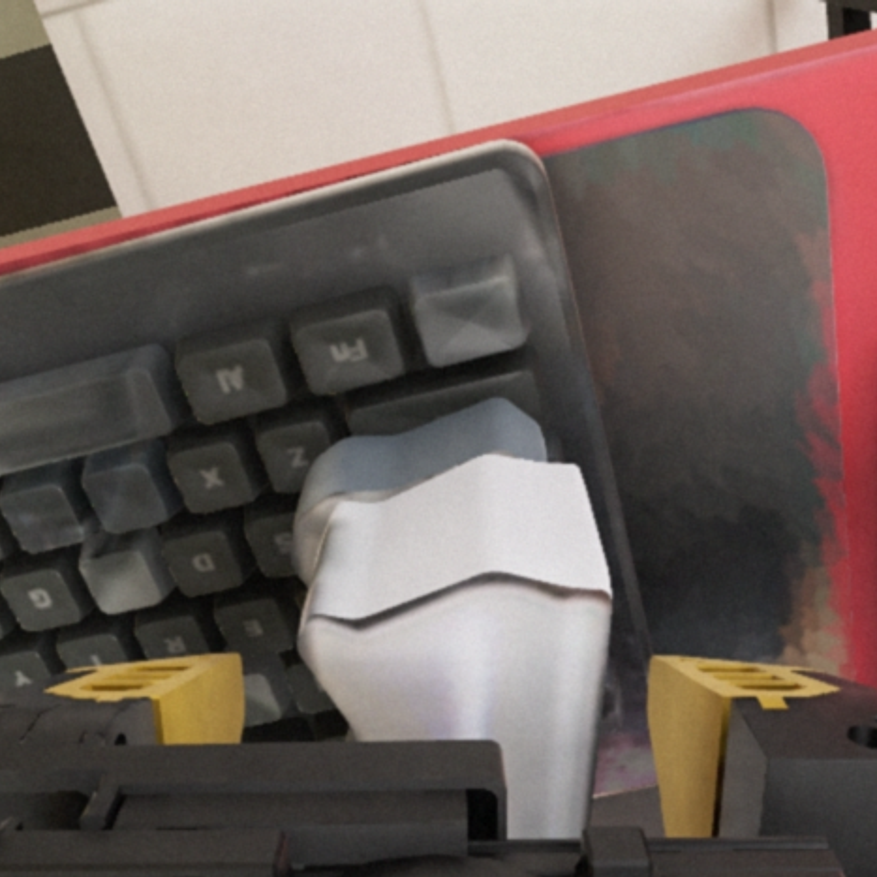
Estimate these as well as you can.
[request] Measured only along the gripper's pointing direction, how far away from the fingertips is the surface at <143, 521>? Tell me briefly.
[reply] Looks like 1.5 cm.
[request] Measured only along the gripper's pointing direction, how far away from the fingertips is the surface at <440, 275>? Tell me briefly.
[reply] Looks like 1.0 cm.
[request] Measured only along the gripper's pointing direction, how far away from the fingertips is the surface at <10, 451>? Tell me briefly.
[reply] Looks like 1.2 cm.
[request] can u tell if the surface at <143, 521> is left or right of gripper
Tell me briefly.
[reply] Looks like left.
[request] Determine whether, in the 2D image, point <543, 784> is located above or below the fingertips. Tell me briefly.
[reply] Point <543, 784> appears below the fingertips in the 2D image.
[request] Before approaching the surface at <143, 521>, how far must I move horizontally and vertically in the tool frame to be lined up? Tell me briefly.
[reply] Move 6.4 cm left and 3.2 cm up.
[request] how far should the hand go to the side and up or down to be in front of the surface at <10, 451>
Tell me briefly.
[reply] It needs 9.0 cm left and 4.8 cm up.
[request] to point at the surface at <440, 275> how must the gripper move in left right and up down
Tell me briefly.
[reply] Roughly 0.1 cm left and 8.4 cm up.
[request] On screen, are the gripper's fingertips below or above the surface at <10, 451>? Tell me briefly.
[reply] The gripper's fingertips appear below the surface at <10, 451> in the 2D image.
